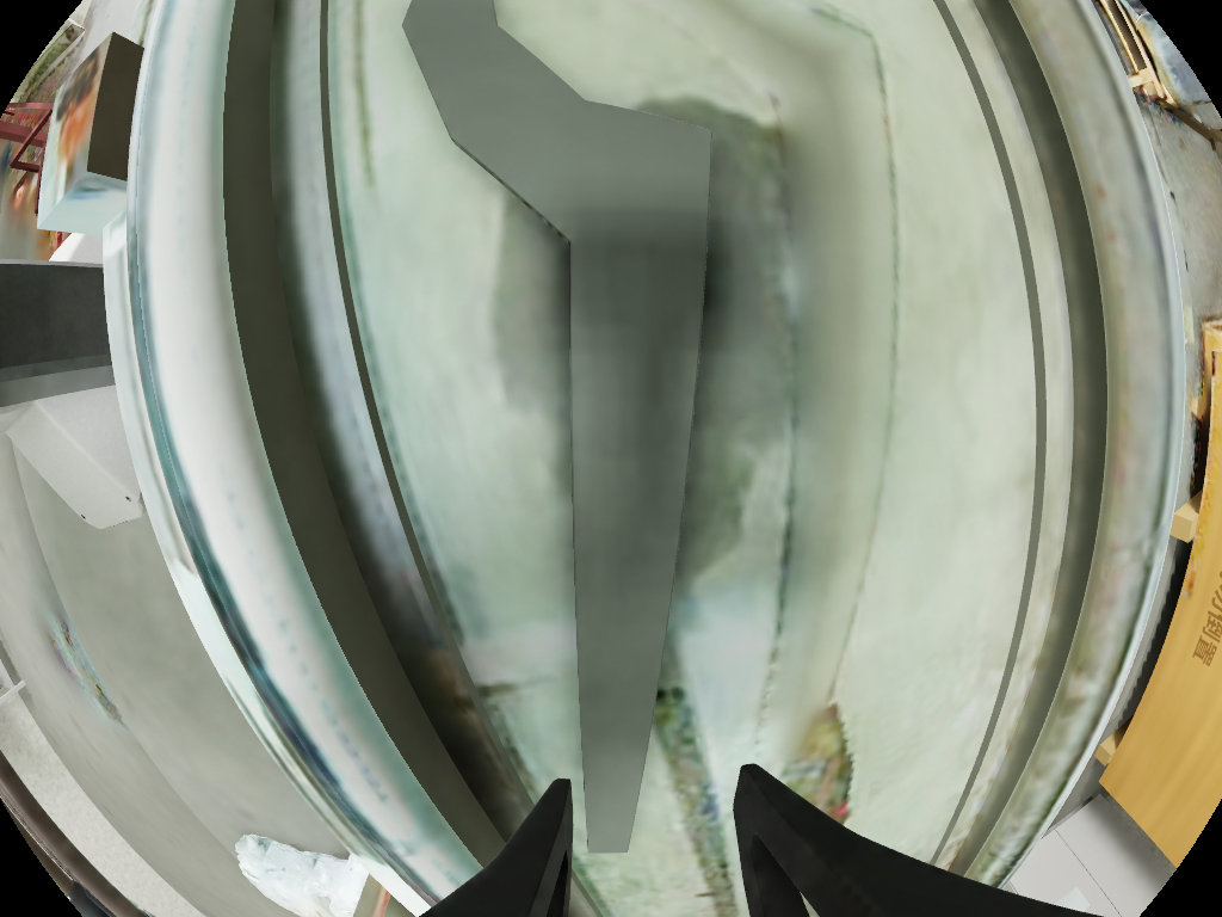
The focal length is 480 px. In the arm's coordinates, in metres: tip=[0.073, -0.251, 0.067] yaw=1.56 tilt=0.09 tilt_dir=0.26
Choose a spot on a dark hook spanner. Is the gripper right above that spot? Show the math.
Dark hook spanner: at (517, 108)
Going straight down, the gripper lands at: (640, 680)
Offset right in the image ~ -0.029 m
Offset up in the image ~ 0.142 m
Image right, in the arm's axes = (cos(yaw), sin(yaw)) = (cos(1.56), sin(1.56)) = (0.011, 1.000)
Image up, in the arm's axes = (-sin(yaw), cos(yaw)) = (-1.000, 0.011)
Move = offset right * image right + offset up * image up = -0.029 * (0.011, 1.000) + 0.142 * (-1.000, 0.011) = (-0.142, -0.027) m
New position = tip + move = (0.073, -0.251) + (-0.142, -0.027) = (-0.069, -0.278) m
Distance to move = sqrt((-0.142)**2 + (-0.027)**2) = 0.145 m
Lined up (within 0.02 m)? 0.145 >= 0.02, so no
